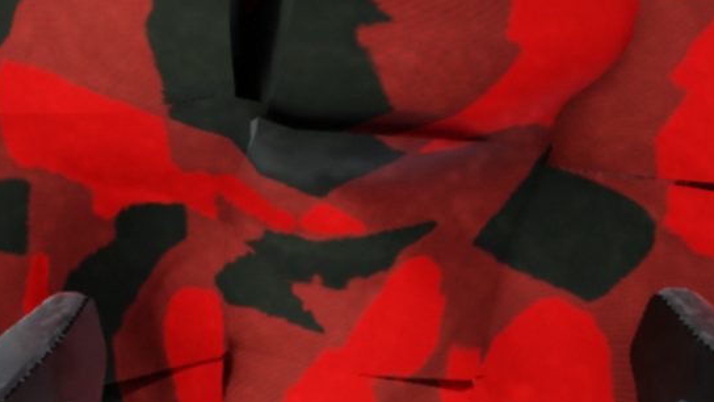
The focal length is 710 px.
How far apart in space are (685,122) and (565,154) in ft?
0.082

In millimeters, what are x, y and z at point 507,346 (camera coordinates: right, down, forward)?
(37, 36, 181)

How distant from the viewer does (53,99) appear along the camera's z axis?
14.4 cm

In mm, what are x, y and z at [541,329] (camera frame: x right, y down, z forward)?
(45, 31, 178)

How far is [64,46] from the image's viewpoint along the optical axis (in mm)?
137

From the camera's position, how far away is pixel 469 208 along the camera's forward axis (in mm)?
164

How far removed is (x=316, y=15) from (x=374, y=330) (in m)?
0.087

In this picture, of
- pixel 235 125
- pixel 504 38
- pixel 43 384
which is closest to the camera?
pixel 43 384

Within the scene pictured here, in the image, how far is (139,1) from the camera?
0.120m

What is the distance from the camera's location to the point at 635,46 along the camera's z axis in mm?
138

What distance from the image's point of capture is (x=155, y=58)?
12.6 cm

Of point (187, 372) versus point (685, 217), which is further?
point (187, 372)

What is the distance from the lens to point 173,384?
0.173 meters

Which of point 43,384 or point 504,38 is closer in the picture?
point 43,384

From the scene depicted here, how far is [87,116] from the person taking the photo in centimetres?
14.6

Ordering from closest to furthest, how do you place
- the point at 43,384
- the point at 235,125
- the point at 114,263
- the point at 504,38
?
1. the point at 43,384
2. the point at 504,38
3. the point at 235,125
4. the point at 114,263

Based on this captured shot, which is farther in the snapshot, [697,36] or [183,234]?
[183,234]

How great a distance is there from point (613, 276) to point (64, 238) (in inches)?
4.96

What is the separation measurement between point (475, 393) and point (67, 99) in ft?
0.392

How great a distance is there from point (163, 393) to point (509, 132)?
102 mm

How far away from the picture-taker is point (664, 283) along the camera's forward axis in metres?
0.164

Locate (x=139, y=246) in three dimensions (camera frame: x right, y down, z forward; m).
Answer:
(-0.054, 0.011, 0.172)
